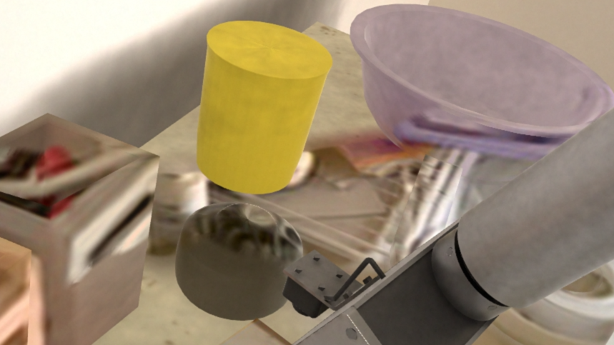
front-most of the spot at <126, 256>, the yellow tub at <266, 97> = The spot at <126, 256>
foreground pick, the dark pot at <238, 271> vs the spot at <33, 253> = The spot at <33, 253>
distance camera to the spot at <49, 284> = 412 mm
farther of the spot at <596, 83> and the spot at <511, 263> = The spot at <596, 83>
camera depth of the spot at <586, 118> = 801 mm
d(the spot at <596, 83>, the dark pot at <238, 271>) = 514 mm
the spot at <438, 269> camera distance = 331 mm
